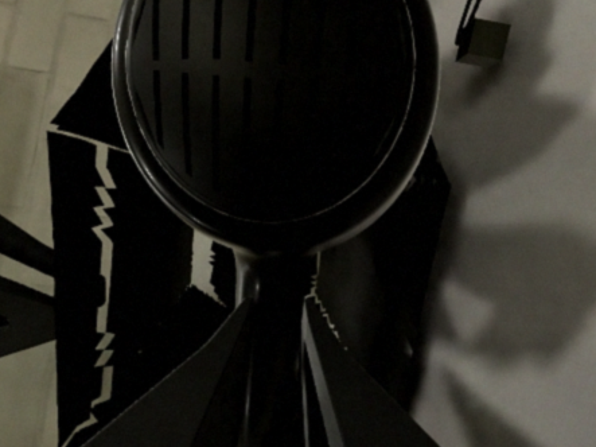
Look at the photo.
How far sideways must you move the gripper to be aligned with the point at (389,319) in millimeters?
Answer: 57 millimetres to the right.
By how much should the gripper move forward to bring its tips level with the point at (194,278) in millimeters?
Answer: Roughly 251 millimetres.
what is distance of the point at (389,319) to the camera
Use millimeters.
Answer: Roughly 153 millimetres.
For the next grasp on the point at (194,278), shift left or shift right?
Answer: Left.
